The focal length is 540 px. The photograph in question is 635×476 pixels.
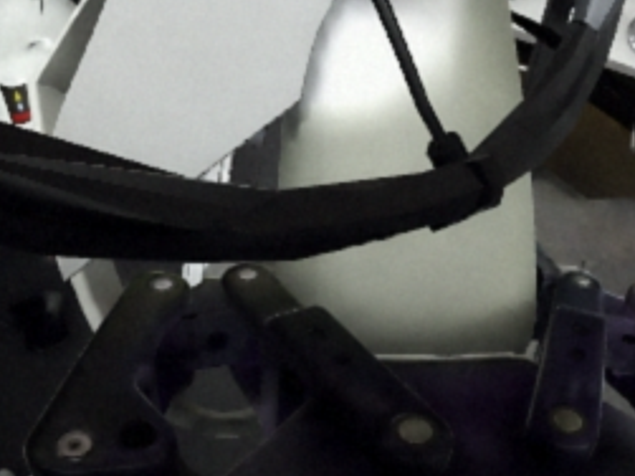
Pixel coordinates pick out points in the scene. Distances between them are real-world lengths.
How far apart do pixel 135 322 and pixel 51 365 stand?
743 mm

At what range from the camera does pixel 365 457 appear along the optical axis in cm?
7.6

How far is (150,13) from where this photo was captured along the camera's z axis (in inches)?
4.69

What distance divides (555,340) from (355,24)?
88 millimetres

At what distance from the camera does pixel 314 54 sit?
0.130 m

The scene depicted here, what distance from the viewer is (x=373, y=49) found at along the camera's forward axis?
12.7 cm

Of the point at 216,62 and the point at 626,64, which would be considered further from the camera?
the point at 626,64

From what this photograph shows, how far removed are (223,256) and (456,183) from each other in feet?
0.087

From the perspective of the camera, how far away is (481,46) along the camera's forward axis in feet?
0.429

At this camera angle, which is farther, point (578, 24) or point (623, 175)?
point (623, 175)

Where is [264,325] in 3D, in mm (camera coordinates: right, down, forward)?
(-10, 16, 101)

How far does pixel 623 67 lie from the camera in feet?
2.536

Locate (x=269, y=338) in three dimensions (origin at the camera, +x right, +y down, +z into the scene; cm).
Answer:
(-0.9, 1.9, 9.9)

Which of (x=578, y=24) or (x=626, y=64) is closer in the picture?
(x=578, y=24)

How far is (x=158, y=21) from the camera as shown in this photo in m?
0.119

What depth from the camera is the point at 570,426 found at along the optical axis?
0.074 metres

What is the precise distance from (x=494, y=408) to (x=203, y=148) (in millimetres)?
80

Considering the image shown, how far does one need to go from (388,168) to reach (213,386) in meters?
0.665

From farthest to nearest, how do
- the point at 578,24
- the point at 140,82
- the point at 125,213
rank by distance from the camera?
the point at 140,82 > the point at 578,24 > the point at 125,213

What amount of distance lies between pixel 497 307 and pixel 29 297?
0.757 metres

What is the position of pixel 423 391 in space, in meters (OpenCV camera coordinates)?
(0.019, 0.027, 0.092)

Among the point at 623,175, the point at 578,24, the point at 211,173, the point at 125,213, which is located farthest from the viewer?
the point at 623,175

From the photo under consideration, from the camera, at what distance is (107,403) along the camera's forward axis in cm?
7.9
